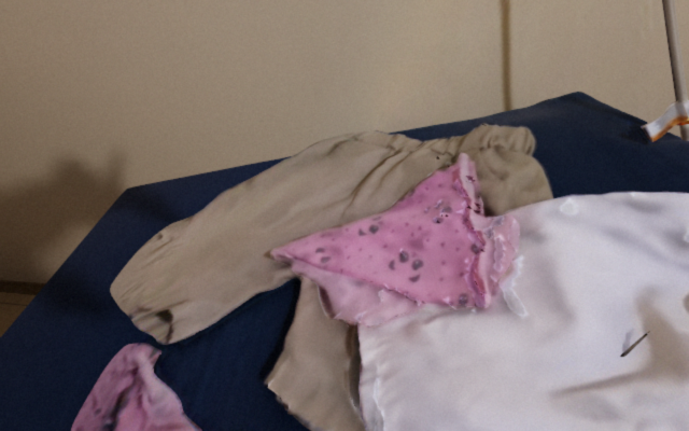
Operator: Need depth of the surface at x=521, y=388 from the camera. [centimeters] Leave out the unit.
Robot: 14.1
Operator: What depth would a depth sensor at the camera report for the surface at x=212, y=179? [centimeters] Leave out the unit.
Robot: 41.8
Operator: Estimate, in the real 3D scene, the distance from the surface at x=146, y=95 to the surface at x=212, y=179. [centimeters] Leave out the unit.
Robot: 50.7
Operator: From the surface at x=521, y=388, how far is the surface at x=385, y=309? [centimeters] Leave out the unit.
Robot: 7.8
